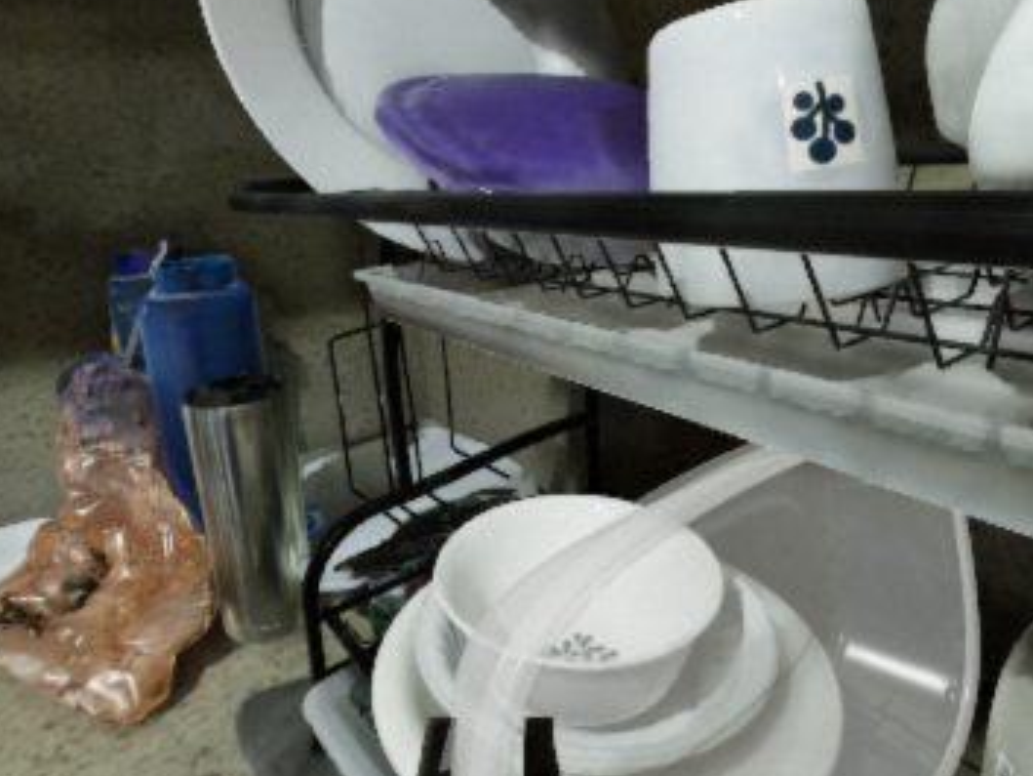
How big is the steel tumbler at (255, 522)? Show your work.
Physical size ≈ 19.9 cm
Edges: (231, 374), (275, 637)
Size in the image = sqrt((275 - 231)^2 + (637 - 374)^2) = 267 px
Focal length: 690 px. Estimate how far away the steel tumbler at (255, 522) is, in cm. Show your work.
Distance from the camera = focal length * physical size / size in the image = 690 * 19.9 / 267 = 51.4 cm
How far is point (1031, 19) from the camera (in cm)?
11.3
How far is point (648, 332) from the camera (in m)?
0.317
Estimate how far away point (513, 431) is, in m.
0.751
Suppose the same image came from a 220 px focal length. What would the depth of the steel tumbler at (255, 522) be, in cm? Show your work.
Distance from the camera = focal length * physical size / size in the image = 220 * 19.9 / 267 = 16.4 cm
